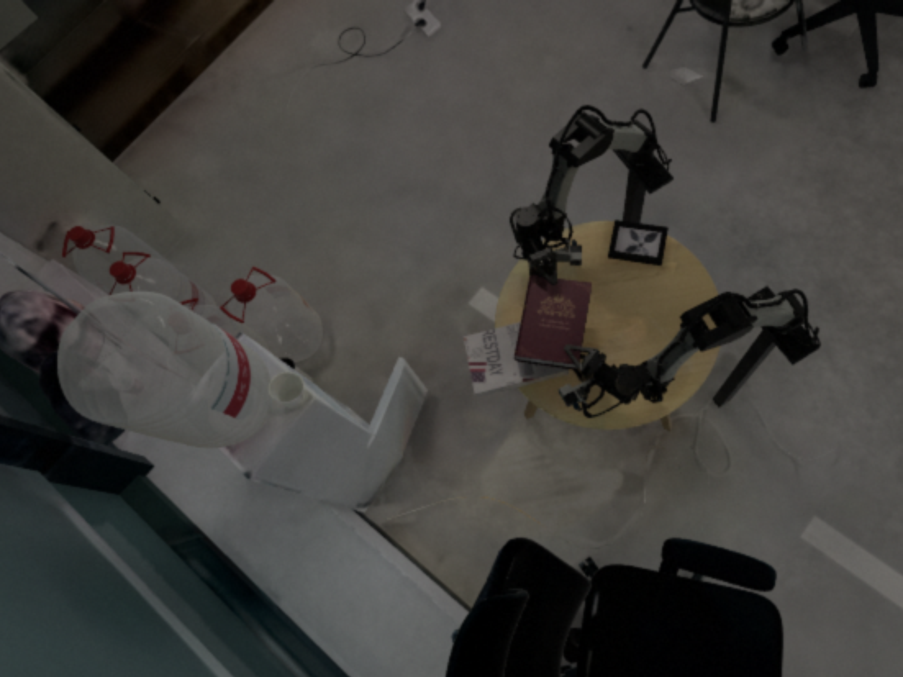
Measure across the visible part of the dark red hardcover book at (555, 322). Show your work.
Real size ~ 16.2 cm
Opposite edges: (521, 316), (584, 327)
Size in pixels = sqrt((584 - 521)**2 + (327 - 316)**2) = 64 px
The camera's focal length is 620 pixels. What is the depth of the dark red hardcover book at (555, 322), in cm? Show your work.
Depth = focal length * real size / size in pixels = 620 * 16.2 / 64 = 156.9 cm
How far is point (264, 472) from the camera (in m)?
1.600
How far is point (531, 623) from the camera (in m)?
1.397
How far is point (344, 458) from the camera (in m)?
1.948
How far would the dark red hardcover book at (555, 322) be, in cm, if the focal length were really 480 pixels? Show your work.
Depth = focal length * real size / size in pixels = 480 * 16.2 / 64 = 121.5 cm
